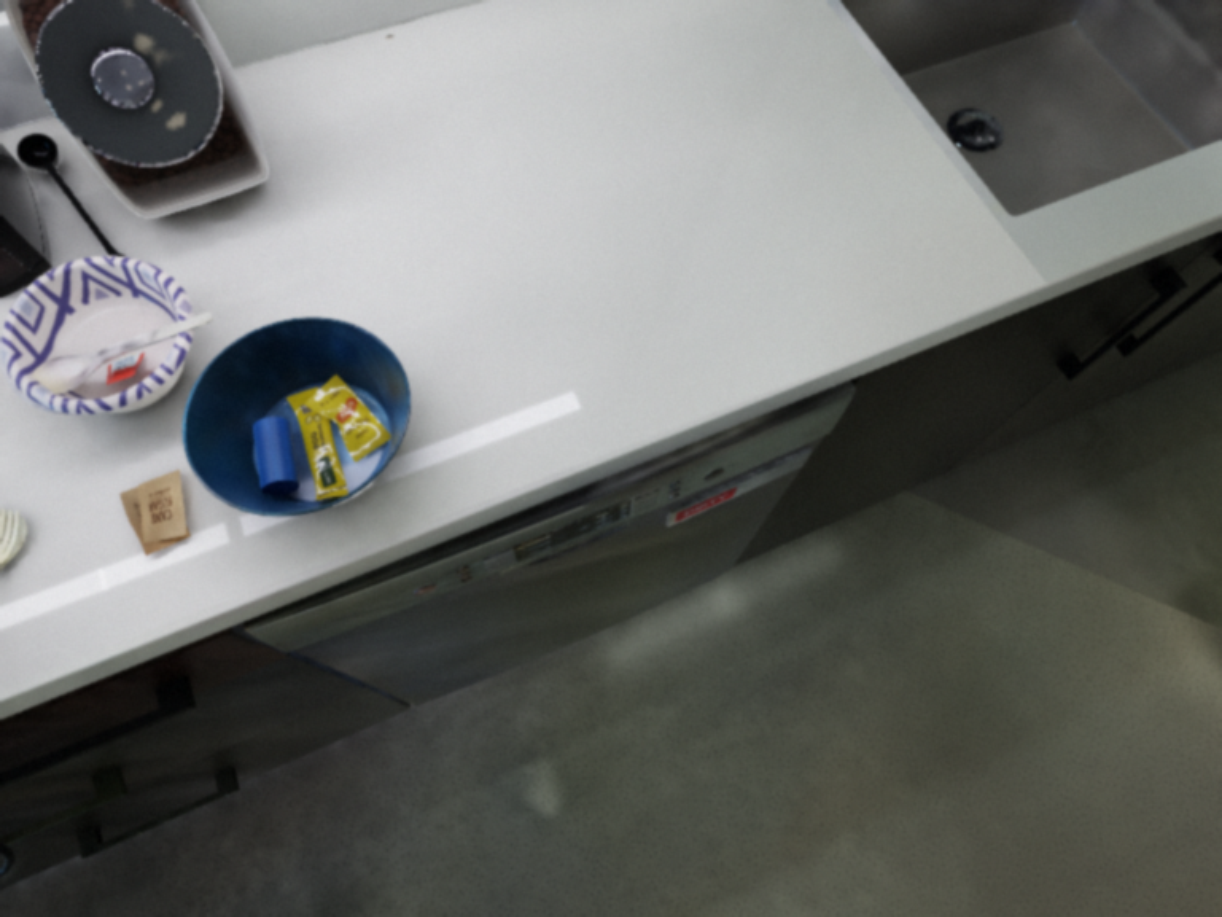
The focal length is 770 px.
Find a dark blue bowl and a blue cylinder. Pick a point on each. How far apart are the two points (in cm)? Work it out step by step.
Dark blue bowl: pixel (229, 470), depth ~ 62.6 cm
Blue cylinder: pixel (277, 444), depth ~ 63.8 cm
Difference across the image ~ 4.0 cm
Depth difference = 63.8 - 62.6 = 1.2 cm
Total distance = sqrt(difference across the image**2 + depth difference**2) = sqrt(4.0**2 + 1.2**2) = 4.2 cm
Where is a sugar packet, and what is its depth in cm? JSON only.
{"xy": [169, 499], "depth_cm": 63.9}
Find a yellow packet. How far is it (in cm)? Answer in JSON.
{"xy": [325, 403], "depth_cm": 67.6}
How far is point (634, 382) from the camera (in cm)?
70.9
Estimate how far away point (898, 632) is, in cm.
149.3
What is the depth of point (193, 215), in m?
0.765
